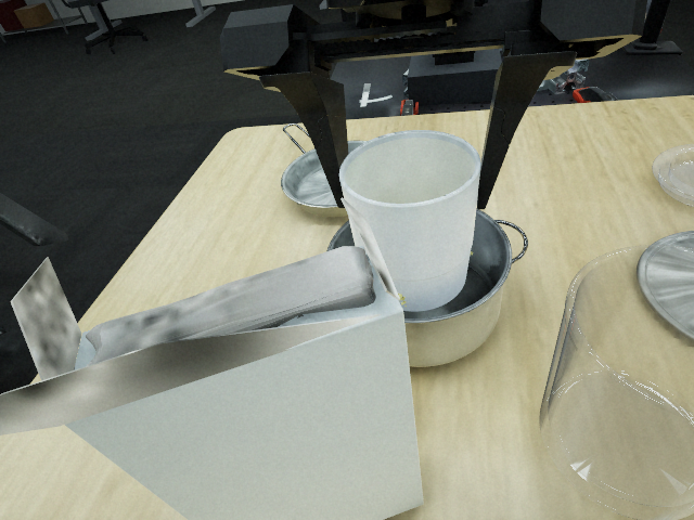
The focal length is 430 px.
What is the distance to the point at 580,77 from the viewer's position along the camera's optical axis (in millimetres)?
648

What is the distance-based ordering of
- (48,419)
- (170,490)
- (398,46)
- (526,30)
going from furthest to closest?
(398,46), (526,30), (170,490), (48,419)

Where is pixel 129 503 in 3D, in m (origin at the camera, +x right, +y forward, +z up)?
(-0.125, 0.247, -0.140)

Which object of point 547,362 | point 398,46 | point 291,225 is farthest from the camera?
point 291,225

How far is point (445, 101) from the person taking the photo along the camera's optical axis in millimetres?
677

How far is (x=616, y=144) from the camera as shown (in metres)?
0.429

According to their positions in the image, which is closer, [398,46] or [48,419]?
[48,419]

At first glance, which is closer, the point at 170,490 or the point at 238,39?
the point at 170,490

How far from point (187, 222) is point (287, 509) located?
0.336 metres

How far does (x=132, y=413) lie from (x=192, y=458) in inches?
1.26

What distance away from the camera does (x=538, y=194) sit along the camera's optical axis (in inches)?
15.41

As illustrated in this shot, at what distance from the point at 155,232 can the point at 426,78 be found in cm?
45.8

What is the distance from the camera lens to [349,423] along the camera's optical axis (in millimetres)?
148

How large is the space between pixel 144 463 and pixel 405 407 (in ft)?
0.277

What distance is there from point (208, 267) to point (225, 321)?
0.290m

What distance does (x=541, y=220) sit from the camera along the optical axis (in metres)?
0.365

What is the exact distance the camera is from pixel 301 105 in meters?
0.222

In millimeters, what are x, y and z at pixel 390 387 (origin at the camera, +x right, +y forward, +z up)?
(14, 140, -41)

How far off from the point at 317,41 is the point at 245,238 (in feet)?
0.762

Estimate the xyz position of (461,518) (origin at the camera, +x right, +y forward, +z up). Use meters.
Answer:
(0.057, 0.216, -0.129)

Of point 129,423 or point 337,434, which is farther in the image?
point 337,434

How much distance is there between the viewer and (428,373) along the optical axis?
27.7 centimetres

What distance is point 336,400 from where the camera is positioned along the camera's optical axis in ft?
0.447
